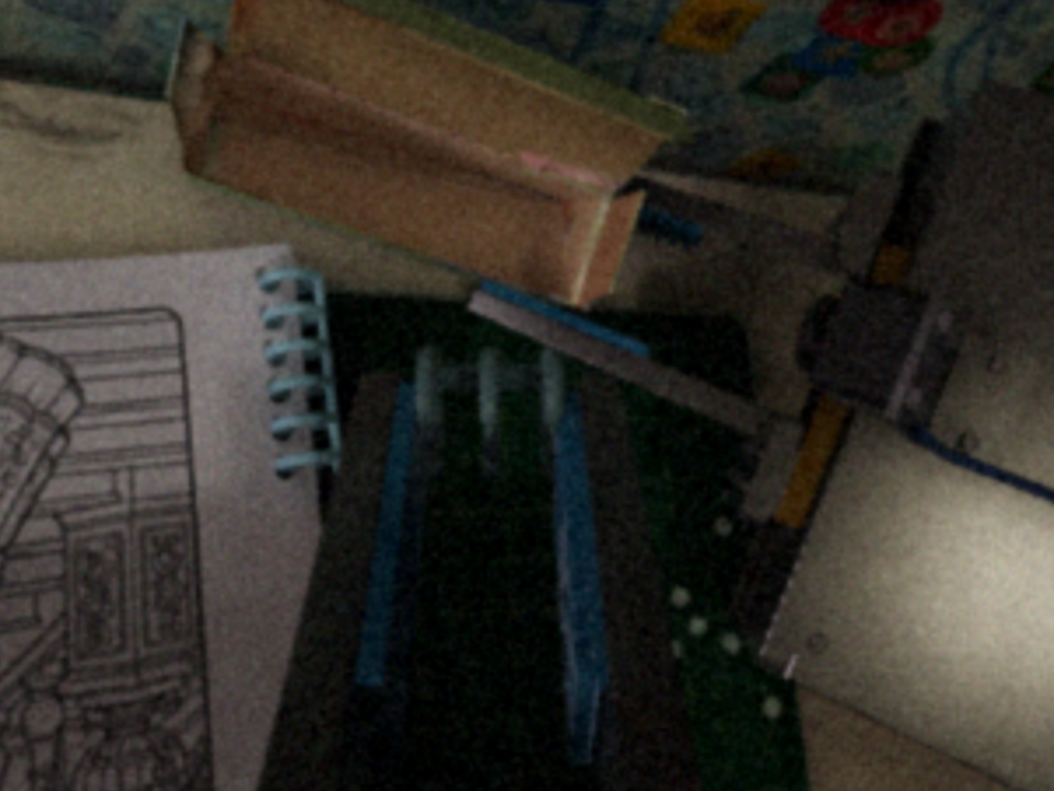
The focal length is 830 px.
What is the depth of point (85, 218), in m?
0.213
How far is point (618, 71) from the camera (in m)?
0.242
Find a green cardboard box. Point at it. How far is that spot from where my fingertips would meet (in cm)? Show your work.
Where the fingertips would meet: at (489, 432), depth ≈ 12.9 cm
Green cardboard box: at (541, 222), depth ≈ 24.8 cm
Ahead = object depth - fingertip depth = 24.8 - 12.9 = 11.9 cm
Right of the fingertips ≈ 1.3 cm
Down from the fingertips ≈ -4.3 cm
Straight-line distance = √(ahead² + right² + down²) = √(11.9² + 1.3² + (-4.3)²) = 12.7 cm
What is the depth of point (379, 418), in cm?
11.5
